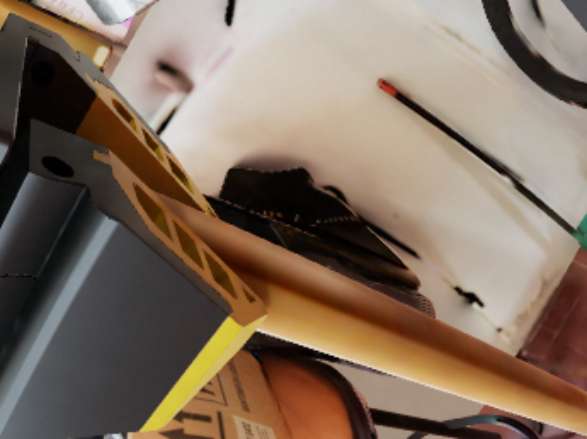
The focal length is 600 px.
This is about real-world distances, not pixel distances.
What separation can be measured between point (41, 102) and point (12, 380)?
0.062 m

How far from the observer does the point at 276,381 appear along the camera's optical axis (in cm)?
82.0

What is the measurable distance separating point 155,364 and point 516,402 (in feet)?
0.585

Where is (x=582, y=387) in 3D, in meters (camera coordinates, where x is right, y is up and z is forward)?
(0.682, -0.371, 1.253)

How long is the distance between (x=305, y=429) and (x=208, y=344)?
2.291 ft

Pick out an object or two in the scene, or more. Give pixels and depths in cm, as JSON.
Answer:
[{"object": "wooden stick", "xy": [535, 393], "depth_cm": 23.7}]

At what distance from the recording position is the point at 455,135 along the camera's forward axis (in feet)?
3.664

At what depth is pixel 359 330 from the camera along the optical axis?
0.553ft

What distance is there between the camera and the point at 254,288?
5.73 inches

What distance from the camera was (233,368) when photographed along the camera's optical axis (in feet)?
2.591

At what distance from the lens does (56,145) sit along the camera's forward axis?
0.096 m

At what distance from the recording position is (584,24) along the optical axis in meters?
0.411

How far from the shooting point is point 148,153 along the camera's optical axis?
0.462ft

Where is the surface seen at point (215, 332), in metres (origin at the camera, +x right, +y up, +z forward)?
(-0.015, -0.021, 0.111)
